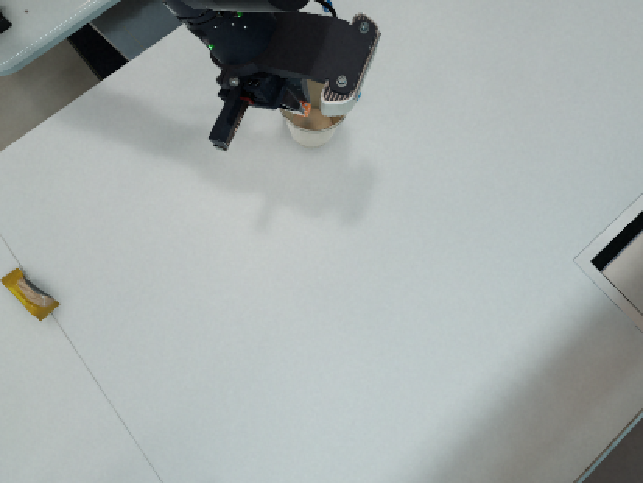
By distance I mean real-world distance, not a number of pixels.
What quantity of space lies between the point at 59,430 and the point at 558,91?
0.71 meters

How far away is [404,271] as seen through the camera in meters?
0.53

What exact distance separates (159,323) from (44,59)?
1.25m

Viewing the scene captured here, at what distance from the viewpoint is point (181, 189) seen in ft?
1.74

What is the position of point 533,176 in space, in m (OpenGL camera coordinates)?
(0.258, 0.086, -0.552)

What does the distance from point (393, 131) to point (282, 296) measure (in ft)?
0.80

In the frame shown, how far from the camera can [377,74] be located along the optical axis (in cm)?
55.6

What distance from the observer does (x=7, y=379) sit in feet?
1.65

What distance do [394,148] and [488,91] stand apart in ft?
0.48

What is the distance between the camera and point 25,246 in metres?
0.52

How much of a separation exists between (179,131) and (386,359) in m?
0.37

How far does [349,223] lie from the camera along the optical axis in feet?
1.76

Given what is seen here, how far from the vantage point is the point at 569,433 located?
1.725 ft

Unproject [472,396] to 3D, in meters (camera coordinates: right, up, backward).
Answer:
(0.162, -0.160, -0.524)

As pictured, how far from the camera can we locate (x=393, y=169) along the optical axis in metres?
0.54

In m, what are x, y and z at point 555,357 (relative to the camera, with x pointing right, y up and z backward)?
(0.257, -0.120, -0.532)

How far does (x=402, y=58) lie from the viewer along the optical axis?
0.56 meters
